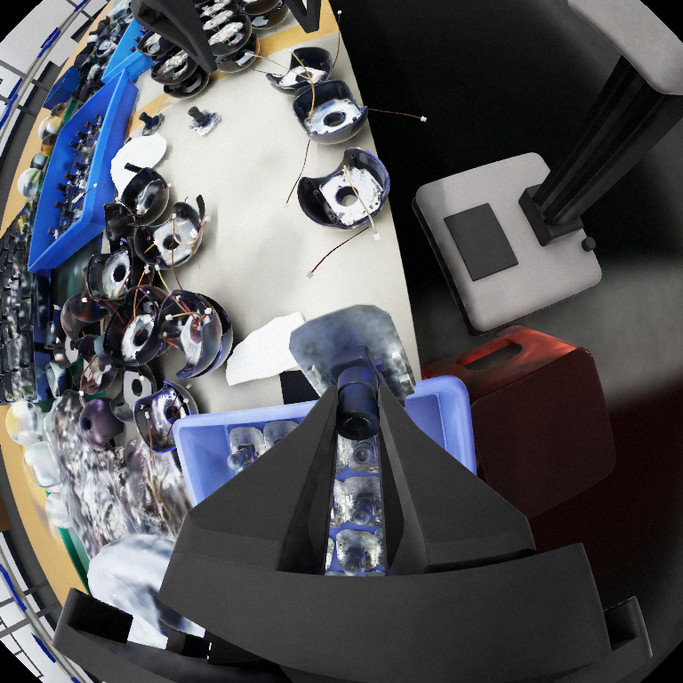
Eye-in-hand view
The range from the camera to the black housing located at <320, 110> is 291 mm.
The distance between the camera and the board located at <356, 334> comes out to 121 mm.
Comparing pixel <439, 367> and pixel <496, 619>, the smaller distance from the camera belongs to pixel <496, 619>.
From where the picture was taken, pixel <562, 285> is about 720 mm away.
The distance from the camera to pixel <542, 386> minus the distance to pixel <384, 231> comes out to 186 mm.
